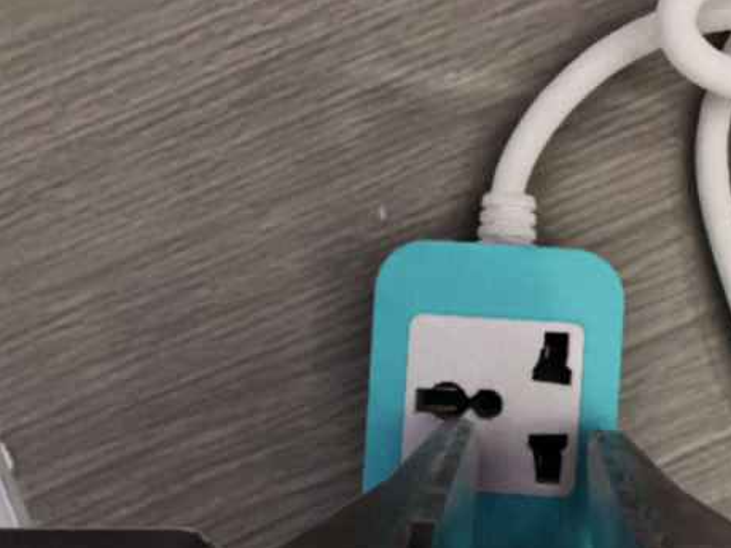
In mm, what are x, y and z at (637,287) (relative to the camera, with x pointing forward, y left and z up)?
(173, -63, -3)

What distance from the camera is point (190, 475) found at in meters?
0.20

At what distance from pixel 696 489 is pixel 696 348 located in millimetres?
33

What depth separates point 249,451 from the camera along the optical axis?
0.632 ft

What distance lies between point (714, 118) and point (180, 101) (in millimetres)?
124

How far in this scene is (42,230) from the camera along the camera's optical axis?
20.6cm

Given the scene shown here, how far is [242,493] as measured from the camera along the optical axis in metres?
0.19

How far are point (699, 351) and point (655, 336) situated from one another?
1.1 cm

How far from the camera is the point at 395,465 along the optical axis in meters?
0.15

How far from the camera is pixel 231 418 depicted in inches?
7.63

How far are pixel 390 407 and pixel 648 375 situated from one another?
6.3 centimetres

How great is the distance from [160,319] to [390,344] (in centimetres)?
6.9

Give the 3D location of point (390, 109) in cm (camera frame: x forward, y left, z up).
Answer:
(18.8, -0.7, 3.8)

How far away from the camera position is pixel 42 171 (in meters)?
0.21

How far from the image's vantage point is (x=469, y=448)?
12.6cm

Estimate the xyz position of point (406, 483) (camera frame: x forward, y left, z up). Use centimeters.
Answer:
(10.4, -0.6, -2.8)

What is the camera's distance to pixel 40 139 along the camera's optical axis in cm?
20.7
